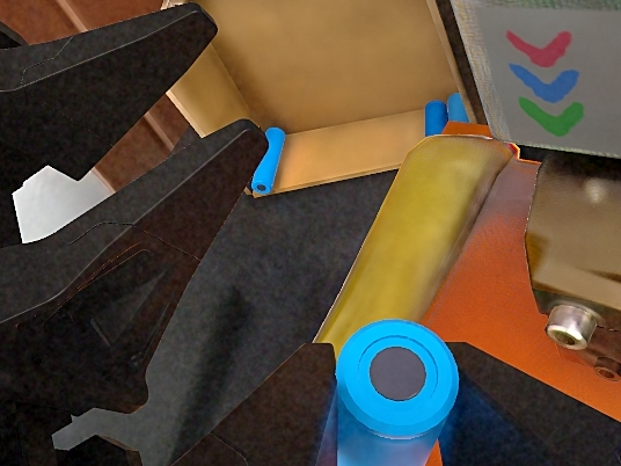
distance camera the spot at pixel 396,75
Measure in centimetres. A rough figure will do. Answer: 50 centimetres.
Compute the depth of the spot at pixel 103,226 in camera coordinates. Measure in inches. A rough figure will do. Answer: 7 inches.
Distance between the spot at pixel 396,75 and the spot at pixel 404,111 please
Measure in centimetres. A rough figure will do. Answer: 3 centimetres.
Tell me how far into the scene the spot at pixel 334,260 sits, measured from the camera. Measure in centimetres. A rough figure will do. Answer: 48 centimetres.
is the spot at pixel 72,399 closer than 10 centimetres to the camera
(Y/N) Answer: N.
